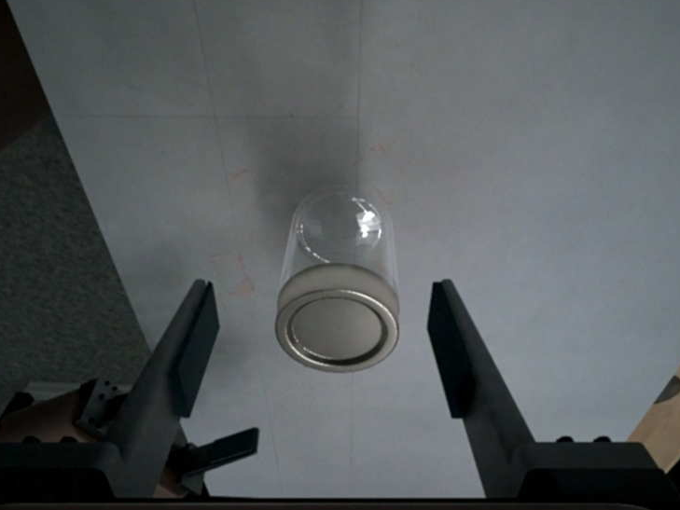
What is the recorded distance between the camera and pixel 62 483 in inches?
3.38

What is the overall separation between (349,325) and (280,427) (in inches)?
12.29

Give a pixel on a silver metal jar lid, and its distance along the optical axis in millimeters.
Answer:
[328, 328], 260 millimeters

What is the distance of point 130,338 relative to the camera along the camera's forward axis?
4.427 feet

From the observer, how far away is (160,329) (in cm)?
42.0

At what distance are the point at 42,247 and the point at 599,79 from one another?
1.263 metres

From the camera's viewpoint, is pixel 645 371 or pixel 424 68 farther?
pixel 645 371

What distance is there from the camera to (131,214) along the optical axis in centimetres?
34.0

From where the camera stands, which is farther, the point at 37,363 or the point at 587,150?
the point at 37,363

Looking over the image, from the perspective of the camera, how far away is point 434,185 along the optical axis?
31.6 cm

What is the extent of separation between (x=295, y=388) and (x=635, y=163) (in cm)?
35.5

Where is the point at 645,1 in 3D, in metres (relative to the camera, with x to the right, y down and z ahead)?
(0.163, -0.135, 0.244)

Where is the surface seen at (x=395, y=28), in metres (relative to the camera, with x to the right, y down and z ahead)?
(0.031, -0.128, 0.255)

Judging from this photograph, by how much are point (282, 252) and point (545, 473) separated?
11.22 inches

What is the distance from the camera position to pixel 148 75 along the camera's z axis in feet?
0.904

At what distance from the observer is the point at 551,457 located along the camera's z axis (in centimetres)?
9.2

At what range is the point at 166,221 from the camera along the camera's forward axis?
34.3 cm

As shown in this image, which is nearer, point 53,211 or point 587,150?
point 587,150
